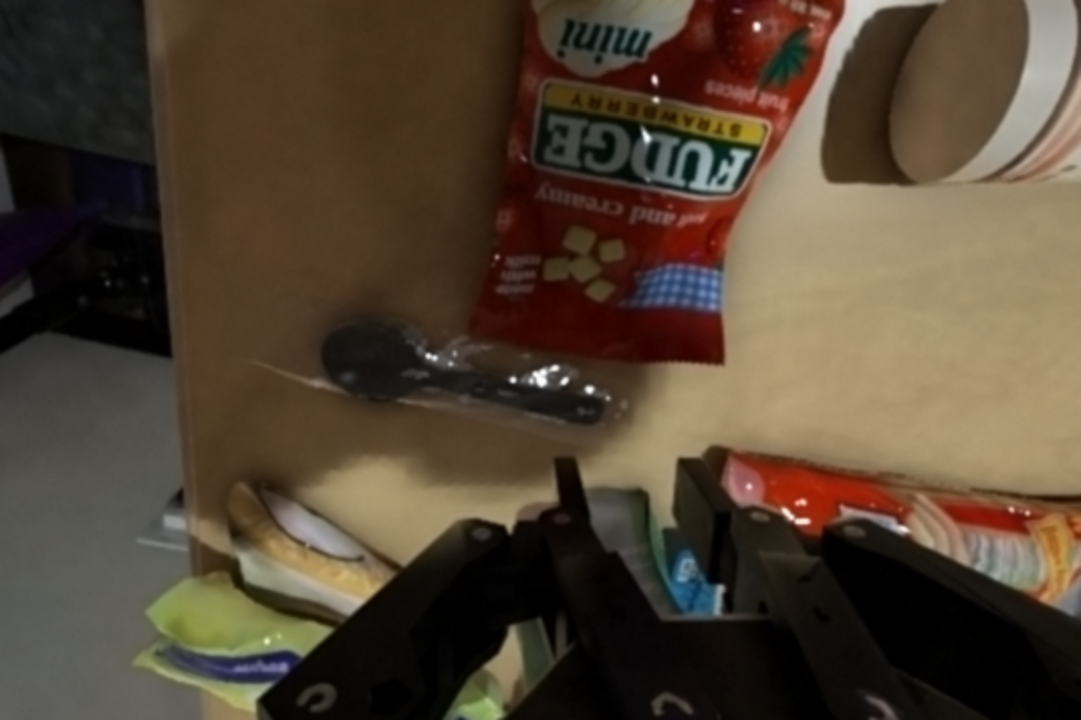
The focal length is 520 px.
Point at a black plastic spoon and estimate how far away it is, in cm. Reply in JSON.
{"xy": [349, 364], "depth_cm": 22.9}
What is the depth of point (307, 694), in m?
0.072
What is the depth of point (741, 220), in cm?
21.0
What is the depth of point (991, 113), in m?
0.147
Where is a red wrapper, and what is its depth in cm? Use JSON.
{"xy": [646, 194], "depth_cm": 17.9}
